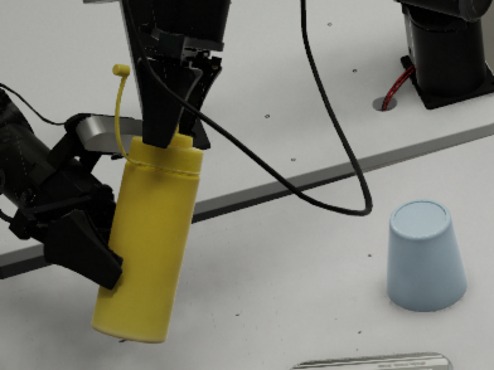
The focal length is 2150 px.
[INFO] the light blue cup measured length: 10 cm
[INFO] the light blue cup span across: 7 cm
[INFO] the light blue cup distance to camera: 192 cm
